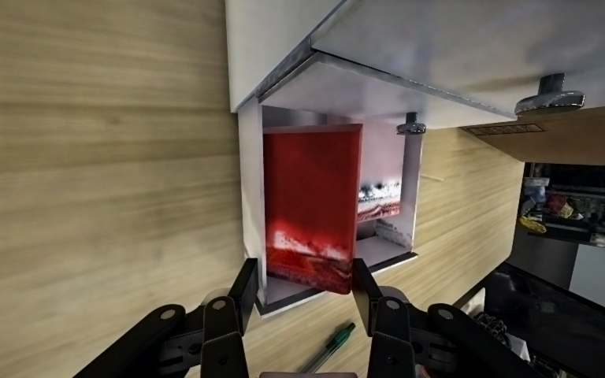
Say the depth of the green pen seen at (312, 367). Answer: 211 millimeters
Say the depth of the surface at (598, 123). Answer: 216 millimeters
Say the depth of the surface at (133, 36). Answer: 114 millimeters
